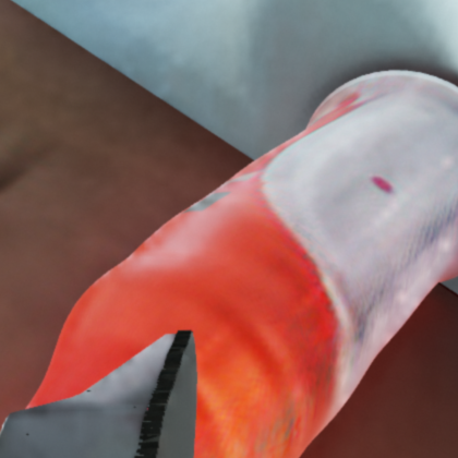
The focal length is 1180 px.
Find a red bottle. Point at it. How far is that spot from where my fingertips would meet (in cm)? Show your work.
Where the fingertips would meet: at (356, 346), depth ≈ 13.4 cm
Red bottle: at (370, 192), depth ≈ 41.6 cm
Forward = object depth - fingertip depth = 41.6 - 13.4 = 28.2 cm
Right of the fingertips ≈ 3.0 cm
Down from the fingertips ≈ -6.0 cm
Total distance = √(forward² + right² + down²) = √(28.2² + 3.0² + (-6.0)²) = 29.0 cm
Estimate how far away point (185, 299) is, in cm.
34.7
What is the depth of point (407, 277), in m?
0.422
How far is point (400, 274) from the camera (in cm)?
41.7
